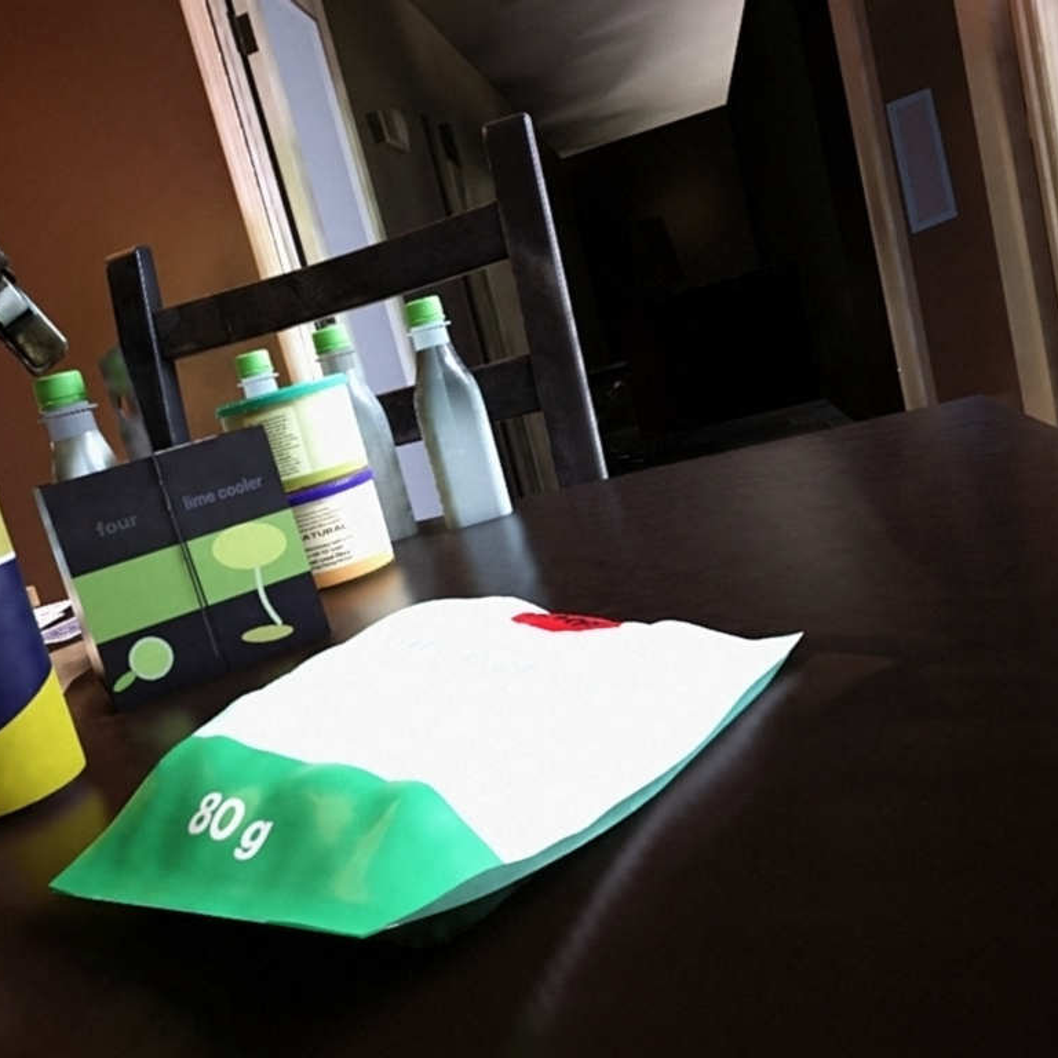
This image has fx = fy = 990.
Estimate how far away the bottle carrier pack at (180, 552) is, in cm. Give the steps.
True size: about 16.6 cm
Endpoints: (111, 348), (221, 673)
Apparent size = sqrt((221 - 111)^2 + (673 - 348)^2) = 343 px
Depth = focal length * true size / apparent size = 990 * 16.6 / 343 = 47.9 cm
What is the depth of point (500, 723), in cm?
25.5
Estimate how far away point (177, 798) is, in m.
0.263
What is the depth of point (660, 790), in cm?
24.6
